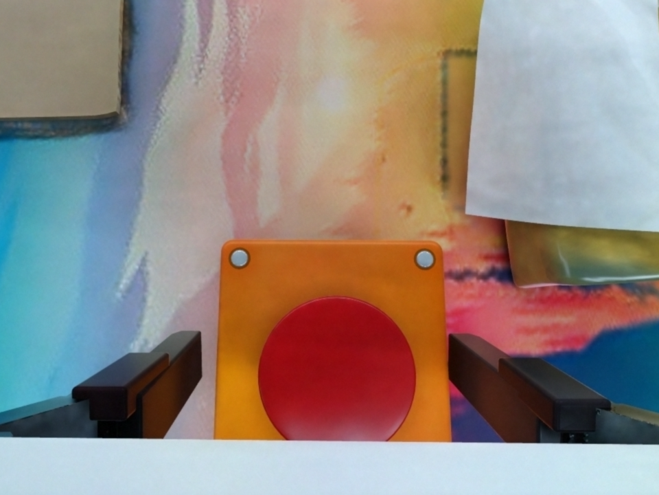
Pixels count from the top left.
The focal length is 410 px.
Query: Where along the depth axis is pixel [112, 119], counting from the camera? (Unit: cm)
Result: It's about 19.7 centimeters away.
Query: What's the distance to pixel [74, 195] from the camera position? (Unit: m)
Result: About 0.190 meters.
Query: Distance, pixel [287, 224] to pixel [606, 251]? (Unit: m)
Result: Around 0.128 meters.
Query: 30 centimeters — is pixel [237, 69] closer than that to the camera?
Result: Yes
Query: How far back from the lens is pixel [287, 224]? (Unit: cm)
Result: The depth is 19.4 centimeters.
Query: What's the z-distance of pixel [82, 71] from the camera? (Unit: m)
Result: Somewhere near 0.193 meters.
